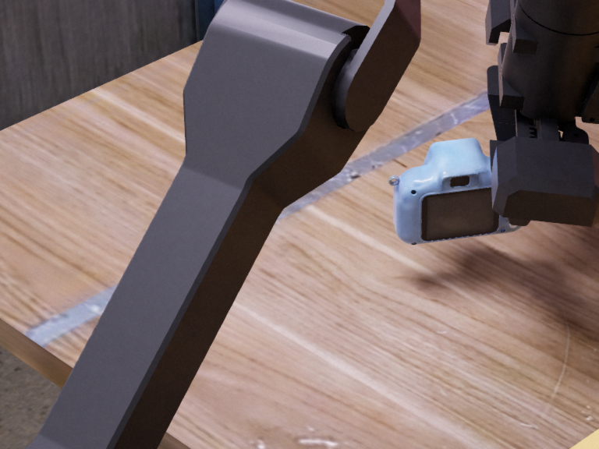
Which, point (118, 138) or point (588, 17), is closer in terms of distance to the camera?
point (588, 17)

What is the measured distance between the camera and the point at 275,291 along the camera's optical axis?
120.9 cm

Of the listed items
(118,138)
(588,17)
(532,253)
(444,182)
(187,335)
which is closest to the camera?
(187,335)

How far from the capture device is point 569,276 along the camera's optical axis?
121.7cm

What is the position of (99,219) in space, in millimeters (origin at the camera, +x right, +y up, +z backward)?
(-133, 3, -1282)

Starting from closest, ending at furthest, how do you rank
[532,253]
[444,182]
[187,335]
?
[187,335]
[444,182]
[532,253]

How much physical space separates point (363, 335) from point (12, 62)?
6.261ft

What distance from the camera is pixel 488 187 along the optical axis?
3.828 feet

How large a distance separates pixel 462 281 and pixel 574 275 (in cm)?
7.1

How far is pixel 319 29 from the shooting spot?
0.851m

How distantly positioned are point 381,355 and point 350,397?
0.044m

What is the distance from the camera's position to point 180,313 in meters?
0.837

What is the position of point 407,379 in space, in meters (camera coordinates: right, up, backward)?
(0.063, -0.091, -1.133)

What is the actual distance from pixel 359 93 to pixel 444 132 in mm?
522

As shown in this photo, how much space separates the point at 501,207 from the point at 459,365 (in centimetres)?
11.5

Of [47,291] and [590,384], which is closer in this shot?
[590,384]

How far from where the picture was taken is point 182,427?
3.608 ft

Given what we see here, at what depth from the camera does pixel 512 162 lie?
1077mm

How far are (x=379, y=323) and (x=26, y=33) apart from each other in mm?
1899

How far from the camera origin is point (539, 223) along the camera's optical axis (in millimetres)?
1269

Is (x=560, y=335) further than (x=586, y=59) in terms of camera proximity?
Yes

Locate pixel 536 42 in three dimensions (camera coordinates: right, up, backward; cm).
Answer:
(13.3, 10.2, -108.3)

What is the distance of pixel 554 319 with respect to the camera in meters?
1.179
